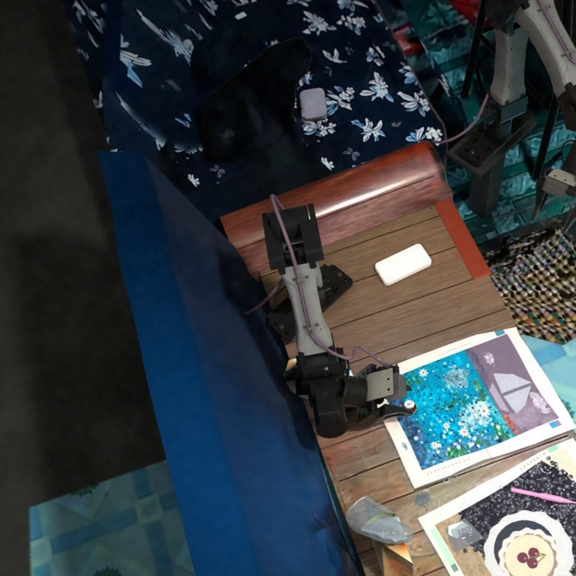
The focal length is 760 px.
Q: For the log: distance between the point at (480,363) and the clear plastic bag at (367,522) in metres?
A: 0.46
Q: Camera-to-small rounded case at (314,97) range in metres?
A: 1.92
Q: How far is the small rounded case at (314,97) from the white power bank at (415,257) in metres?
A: 0.52
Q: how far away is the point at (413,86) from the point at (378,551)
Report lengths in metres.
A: 1.16
